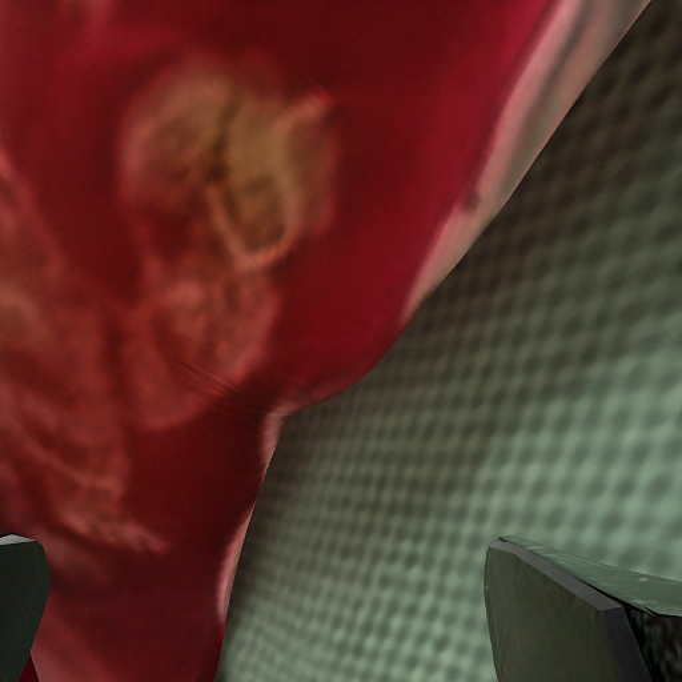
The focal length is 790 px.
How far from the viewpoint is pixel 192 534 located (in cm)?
22.9

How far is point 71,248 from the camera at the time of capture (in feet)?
0.55

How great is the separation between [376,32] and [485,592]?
93 millimetres

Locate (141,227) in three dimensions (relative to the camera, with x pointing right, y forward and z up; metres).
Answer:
(-0.040, 0.158, 0.023)

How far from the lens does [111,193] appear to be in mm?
157

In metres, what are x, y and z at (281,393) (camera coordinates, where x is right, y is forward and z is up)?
(-0.013, 0.172, -0.011)

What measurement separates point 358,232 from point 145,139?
0.04 metres

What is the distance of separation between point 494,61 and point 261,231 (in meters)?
0.05

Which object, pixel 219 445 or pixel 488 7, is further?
pixel 219 445

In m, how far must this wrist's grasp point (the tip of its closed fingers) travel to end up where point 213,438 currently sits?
0.07

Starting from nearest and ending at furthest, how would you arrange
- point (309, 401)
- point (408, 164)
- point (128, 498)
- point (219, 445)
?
1. point (408, 164)
2. point (309, 401)
3. point (219, 445)
4. point (128, 498)

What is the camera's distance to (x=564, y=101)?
111 millimetres

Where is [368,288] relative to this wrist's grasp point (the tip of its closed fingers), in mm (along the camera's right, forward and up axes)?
(18, 18, 40)

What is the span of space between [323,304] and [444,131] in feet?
0.14

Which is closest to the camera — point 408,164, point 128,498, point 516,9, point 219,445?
point 516,9

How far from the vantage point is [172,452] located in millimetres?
204

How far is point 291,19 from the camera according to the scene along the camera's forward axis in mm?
131

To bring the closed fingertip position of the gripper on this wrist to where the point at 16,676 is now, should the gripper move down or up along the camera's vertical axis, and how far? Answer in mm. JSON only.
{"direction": "down", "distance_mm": 20}

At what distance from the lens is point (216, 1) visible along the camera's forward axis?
0.13 meters

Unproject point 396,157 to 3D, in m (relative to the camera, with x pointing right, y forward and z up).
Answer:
(0.009, 0.134, 0.031)

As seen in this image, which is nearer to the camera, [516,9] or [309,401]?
[516,9]

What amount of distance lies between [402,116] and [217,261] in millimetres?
48

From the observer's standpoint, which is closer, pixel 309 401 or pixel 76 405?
pixel 309 401

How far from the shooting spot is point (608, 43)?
104 mm

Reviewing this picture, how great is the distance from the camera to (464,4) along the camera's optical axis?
117 millimetres

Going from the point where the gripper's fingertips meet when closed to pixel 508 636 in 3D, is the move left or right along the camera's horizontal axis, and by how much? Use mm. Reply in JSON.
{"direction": "right", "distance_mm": 38}

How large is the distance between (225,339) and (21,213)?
53mm
